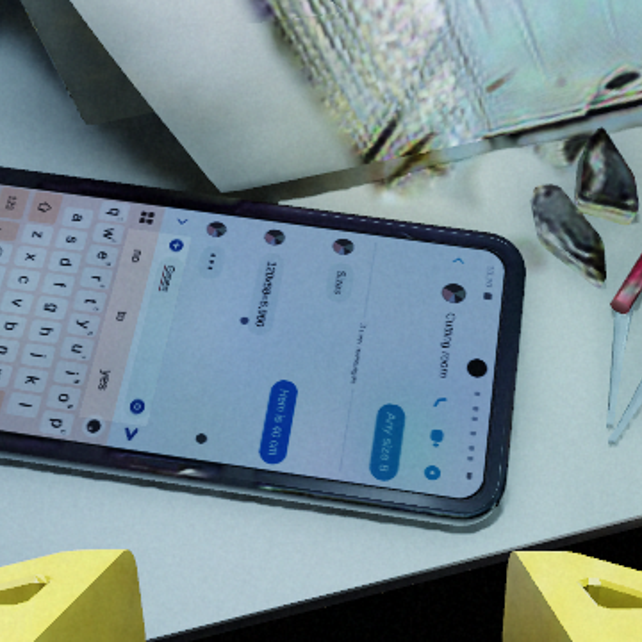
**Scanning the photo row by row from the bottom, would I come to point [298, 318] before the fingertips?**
No.

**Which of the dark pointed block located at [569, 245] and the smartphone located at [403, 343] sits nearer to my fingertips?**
The smartphone is the closer one.

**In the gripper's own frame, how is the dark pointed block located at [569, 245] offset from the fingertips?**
In the end effector's own frame, reaching the dark pointed block located at [569, 245] takes a move of 0.061 metres right, 0.031 metres down and 0.171 metres forward.

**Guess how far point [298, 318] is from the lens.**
I'd estimate 0.238 metres.

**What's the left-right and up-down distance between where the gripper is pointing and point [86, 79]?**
0.072 metres left and 0.011 metres up, roughly.

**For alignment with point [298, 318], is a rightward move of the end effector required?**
No

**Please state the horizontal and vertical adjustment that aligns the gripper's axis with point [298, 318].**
In the gripper's frame, pointing the fingers straight at point [298, 318] calls for a shift of 0.014 metres left and 0.044 metres down.

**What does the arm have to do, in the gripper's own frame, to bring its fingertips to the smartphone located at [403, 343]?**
The gripper should go 0.014 metres right, 0.049 metres down and 0.147 metres forward.

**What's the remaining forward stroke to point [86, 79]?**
About 0.188 metres along the axis.

